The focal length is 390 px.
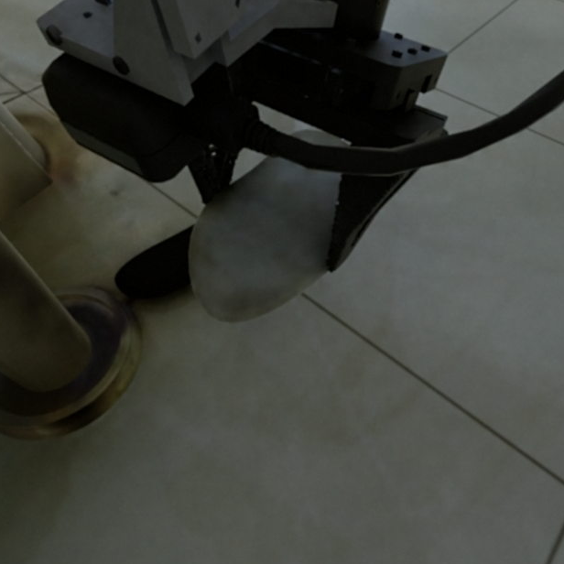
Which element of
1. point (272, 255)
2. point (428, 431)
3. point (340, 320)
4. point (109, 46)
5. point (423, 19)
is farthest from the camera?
point (423, 19)

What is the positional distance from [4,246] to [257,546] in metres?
0.193

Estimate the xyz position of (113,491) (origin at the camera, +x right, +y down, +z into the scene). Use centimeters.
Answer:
(-9.6, 12.1, 22.0)

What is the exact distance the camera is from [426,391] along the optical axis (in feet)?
0.804

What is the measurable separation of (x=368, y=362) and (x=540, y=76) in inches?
16.35

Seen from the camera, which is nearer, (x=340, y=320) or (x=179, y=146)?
(x=179, y=146)

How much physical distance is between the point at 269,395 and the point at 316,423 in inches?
1.36

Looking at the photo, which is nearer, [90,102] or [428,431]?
[90,102]

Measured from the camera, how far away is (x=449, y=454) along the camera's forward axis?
8.73 inches

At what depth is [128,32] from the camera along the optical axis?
0.093 meters

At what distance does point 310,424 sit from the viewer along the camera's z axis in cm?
23.6

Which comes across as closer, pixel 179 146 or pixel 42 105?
pixel 179 146

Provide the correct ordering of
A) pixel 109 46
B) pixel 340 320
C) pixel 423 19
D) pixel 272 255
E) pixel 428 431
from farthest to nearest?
1. pixel 423 19
2. pixel 340 320
3. pixel 428 431
4. pixel 272 255
5. pixel 109 46

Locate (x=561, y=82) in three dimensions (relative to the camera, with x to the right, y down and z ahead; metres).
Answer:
(0.073, -0.051, 0.103)

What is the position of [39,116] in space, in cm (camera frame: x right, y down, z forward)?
(-24.4, -16.3, 43.0)

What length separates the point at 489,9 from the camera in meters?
0.543

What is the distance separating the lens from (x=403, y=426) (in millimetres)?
233

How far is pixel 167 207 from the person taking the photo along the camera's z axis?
1.146 feet

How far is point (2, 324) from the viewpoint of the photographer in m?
0.192

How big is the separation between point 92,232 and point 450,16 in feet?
1.715

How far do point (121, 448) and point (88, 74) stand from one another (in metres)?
0.202

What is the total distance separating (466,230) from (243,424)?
0.236m

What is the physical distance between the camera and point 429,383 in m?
0.248
